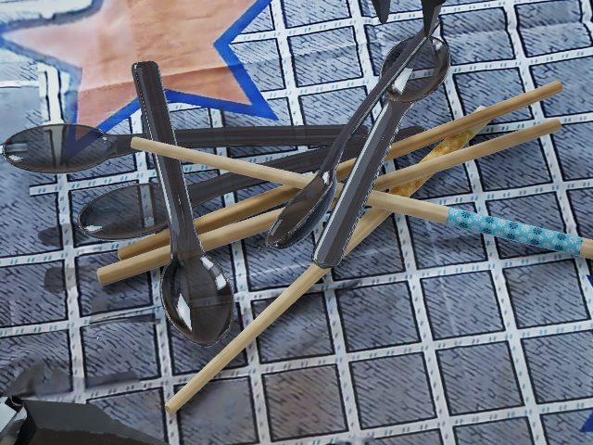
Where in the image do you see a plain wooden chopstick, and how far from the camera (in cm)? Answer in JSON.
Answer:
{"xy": [434, 135], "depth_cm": 112.0}

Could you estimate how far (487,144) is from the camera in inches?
43.75

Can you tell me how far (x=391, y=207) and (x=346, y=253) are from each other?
0.102 feet

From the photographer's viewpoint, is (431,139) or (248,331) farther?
(431,139)

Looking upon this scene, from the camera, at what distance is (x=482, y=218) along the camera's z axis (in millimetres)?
1081

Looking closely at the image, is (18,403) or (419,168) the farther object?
(419,168)

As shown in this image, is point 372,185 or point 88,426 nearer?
point 88,426

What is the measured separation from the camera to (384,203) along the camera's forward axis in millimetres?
1086

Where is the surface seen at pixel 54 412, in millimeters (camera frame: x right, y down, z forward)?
(-71, 55, 663)

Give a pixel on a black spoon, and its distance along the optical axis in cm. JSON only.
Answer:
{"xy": [287, 224], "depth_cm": 107.5}

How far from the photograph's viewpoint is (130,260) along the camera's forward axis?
1077mm

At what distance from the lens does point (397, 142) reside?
1119 millimetres

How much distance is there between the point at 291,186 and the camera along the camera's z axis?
1.103 m

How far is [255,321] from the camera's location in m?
1.052

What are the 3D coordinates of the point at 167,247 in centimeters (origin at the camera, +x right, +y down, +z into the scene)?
(-6.2, 1.2, 108.1)

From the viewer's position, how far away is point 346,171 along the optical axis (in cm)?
110.9

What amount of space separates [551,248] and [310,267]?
0.377 feet

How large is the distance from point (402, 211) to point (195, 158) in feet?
0.341

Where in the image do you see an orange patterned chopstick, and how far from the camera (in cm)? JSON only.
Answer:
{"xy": [239, 344], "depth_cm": 104.4}
